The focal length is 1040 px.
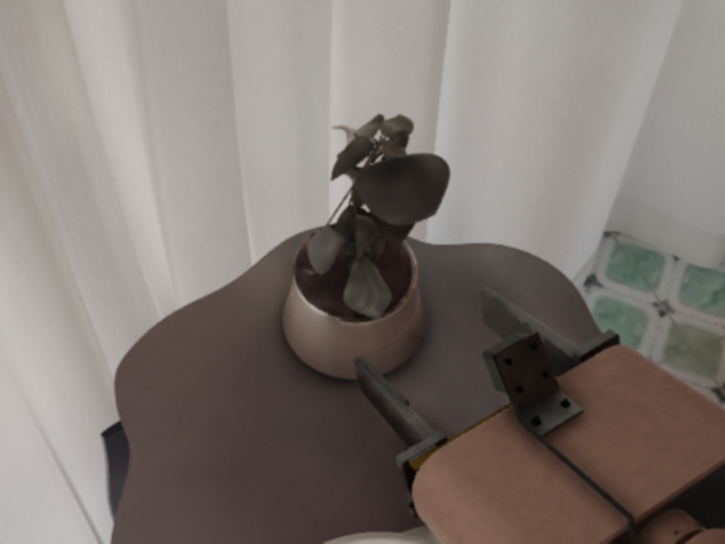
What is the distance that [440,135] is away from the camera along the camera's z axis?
3.606ft

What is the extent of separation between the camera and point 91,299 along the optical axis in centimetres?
90.9

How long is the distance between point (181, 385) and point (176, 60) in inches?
8.71

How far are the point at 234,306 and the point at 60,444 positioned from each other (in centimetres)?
18.8

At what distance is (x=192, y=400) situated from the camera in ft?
2.221

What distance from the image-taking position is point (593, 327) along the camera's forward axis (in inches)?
28.10

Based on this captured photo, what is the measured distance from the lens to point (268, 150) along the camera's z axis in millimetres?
836

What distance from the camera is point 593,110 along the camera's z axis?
3.252 ft

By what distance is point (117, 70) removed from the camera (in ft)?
2.859

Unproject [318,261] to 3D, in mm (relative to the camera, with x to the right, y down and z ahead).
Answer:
(-23, -5, 558)

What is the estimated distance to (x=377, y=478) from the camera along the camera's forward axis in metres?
0.648

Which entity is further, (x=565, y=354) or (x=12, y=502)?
(x=12, y=502)

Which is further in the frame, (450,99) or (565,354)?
(450,99)

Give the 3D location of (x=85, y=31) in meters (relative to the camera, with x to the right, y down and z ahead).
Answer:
(-0.232, -0.200, 0.869)

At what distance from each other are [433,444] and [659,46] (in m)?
0.632

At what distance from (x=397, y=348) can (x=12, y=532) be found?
327mm

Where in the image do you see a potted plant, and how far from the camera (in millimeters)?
(366, 269), 601 millimeters

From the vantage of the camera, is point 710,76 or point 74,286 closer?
point 74,286
